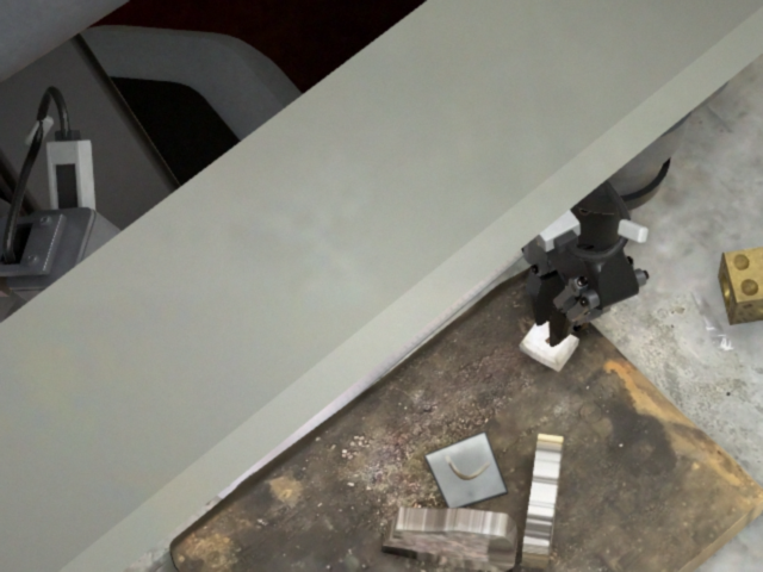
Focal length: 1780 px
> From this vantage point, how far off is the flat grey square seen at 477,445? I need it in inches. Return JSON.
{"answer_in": 43}
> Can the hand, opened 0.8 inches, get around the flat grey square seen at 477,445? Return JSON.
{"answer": false}
